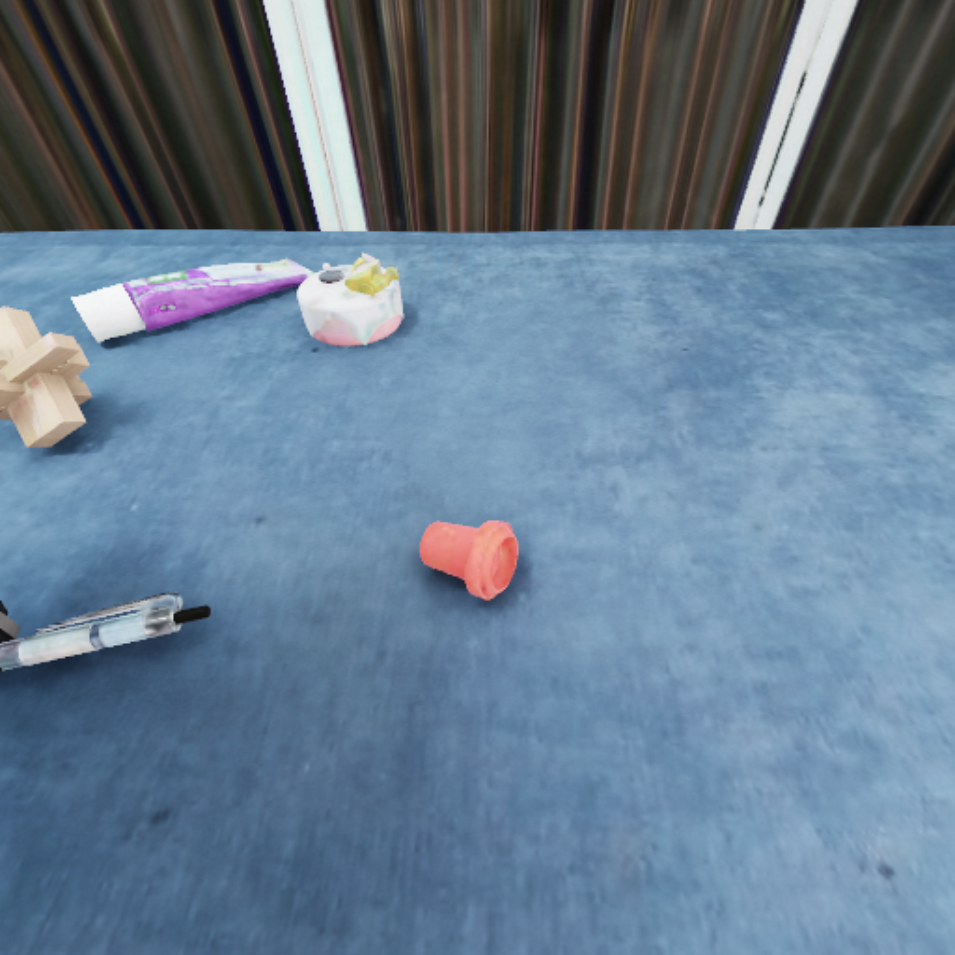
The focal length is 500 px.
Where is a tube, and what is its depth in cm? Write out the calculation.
Location: (174, 301)
Edge pixels: (134, 307), (294, 261)
Apparent size = √((294 - 134)² + (307 - 261)²) = 166 px
True size ≈ 13.1 cm
Depth = focal length × true size / apparent size = 500 × 13.1 / 166 = 39.5 cm
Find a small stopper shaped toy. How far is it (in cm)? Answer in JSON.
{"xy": [482, 551], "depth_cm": 18.4}
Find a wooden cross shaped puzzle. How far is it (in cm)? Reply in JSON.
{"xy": [51, 405], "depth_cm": 26.0}
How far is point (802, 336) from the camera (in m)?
0.338
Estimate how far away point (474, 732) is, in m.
0.168
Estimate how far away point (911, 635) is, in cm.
18.8
